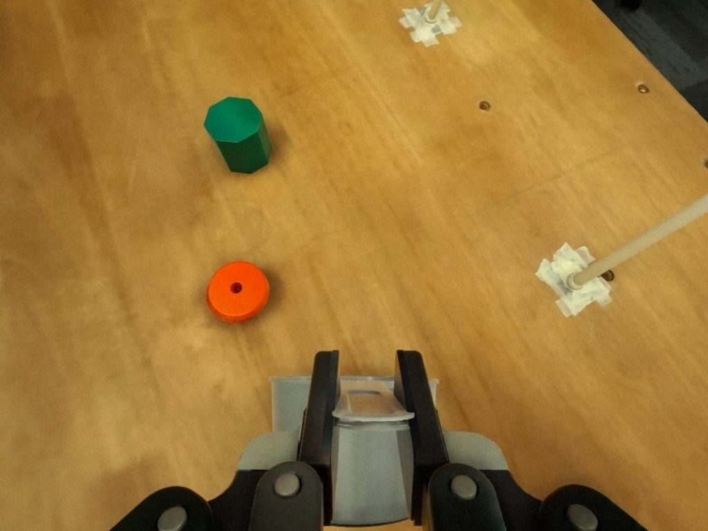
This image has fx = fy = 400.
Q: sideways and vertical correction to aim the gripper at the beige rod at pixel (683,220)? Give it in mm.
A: 158 to the right and 17 up
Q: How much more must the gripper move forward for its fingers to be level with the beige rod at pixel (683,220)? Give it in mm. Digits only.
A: 96
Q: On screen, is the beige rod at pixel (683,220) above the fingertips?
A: yes
